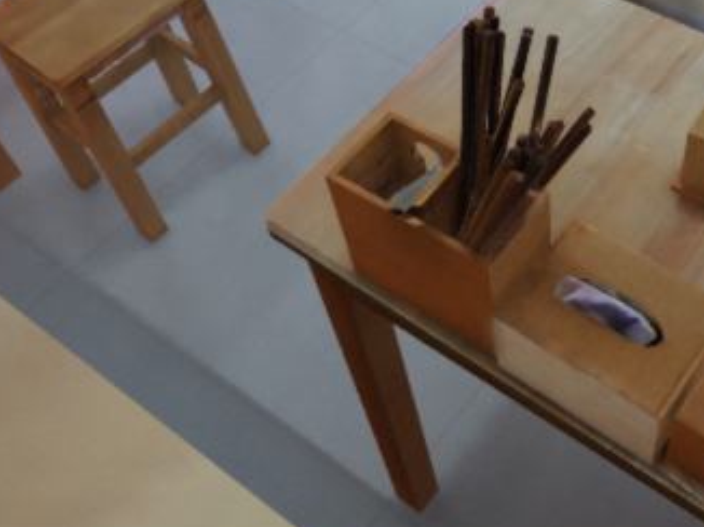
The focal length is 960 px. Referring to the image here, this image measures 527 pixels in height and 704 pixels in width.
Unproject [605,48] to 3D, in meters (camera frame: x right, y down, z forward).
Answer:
(0.280, -0.239, 1.022)

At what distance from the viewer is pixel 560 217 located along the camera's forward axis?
2.979 feet

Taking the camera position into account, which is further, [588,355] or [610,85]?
[610,85]

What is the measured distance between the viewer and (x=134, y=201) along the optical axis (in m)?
1.863

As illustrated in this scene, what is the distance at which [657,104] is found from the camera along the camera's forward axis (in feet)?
3.166

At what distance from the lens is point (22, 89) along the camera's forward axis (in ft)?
5.994

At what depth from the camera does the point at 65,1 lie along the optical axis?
1.705 metres

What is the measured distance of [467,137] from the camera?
738 millimetres

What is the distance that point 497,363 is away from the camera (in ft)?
2.736

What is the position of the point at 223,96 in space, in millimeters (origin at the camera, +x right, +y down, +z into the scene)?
(-246, -328, 1905)

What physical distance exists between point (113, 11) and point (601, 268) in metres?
1.167

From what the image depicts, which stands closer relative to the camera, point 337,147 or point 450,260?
point 450,260

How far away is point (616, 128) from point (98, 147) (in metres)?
1.057

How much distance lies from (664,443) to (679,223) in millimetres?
230

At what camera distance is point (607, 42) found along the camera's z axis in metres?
1.027

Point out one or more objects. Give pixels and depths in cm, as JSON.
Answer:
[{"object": "wooden chopstick holder", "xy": [471, 290], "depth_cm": 76.8}, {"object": "wooden tissue box", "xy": [566, 357], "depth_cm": 73.1}]

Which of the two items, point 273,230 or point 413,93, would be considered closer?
point 273,230

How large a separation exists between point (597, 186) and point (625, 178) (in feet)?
0.099
